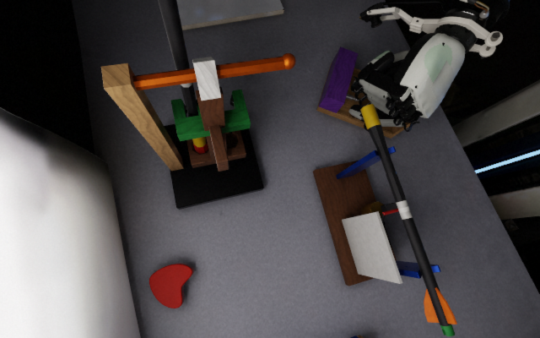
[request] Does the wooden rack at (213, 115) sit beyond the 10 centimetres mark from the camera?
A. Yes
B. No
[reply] A
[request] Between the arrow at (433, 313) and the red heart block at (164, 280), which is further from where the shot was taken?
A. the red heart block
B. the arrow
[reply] A
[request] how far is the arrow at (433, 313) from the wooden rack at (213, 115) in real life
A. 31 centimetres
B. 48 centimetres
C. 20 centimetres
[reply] A
